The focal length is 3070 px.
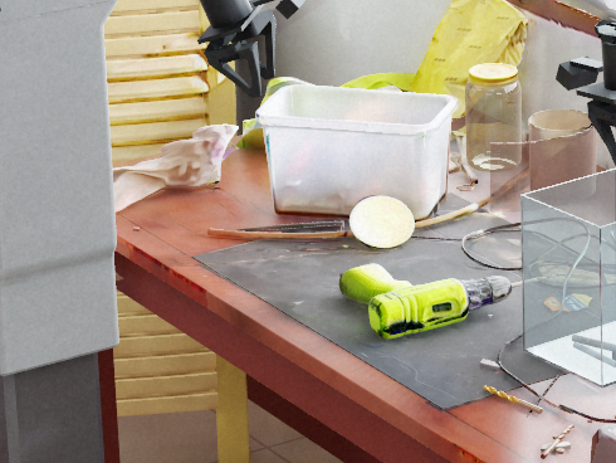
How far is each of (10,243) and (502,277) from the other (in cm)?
66.4

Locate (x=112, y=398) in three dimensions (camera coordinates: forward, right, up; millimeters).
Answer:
(4368, -278, -237)

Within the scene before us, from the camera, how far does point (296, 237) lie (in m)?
4.028

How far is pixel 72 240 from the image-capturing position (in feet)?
11.369

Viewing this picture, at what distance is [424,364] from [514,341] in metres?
0.126

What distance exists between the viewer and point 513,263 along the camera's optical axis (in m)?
3.928

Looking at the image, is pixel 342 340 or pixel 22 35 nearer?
pixel 22 35

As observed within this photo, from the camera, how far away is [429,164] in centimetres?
402.9

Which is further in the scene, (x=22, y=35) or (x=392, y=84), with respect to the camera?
(x=392, y=84)

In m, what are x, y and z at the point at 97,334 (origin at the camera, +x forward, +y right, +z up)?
(3.531, -0.242, -0.118)

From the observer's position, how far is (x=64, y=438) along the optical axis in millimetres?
3575

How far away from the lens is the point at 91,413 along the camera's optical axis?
3.584 meters

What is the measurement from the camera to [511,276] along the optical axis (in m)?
3.887

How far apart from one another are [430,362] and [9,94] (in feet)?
2.043

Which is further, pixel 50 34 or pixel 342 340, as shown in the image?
pixel 342 340

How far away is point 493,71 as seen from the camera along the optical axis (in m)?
4.234

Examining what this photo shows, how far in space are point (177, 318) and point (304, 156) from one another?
10.75 inches
